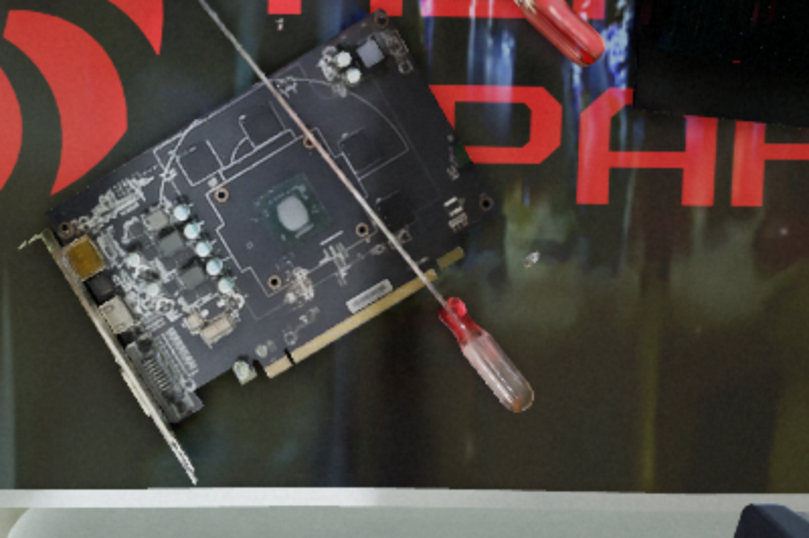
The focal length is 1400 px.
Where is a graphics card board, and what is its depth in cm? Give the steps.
Position in the image: (176, 241)
Endpoints: (113, 353), (337, 173)
Size in the image = sqrt((337 - 113)^2 + (353 - 173)^2) = 287 px
Physical size ≈ 12.3 cm
Depth = focal length * physical size / size in the image = 1400 * 12.3 / 287 = 60.0 cm
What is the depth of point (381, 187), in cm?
60.3
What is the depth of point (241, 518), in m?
0.749
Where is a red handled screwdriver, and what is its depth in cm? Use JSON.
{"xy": [543, 11], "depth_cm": 58.7}
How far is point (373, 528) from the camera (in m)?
0.735
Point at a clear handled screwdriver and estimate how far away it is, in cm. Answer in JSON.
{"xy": [516, 383], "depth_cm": 60.8}
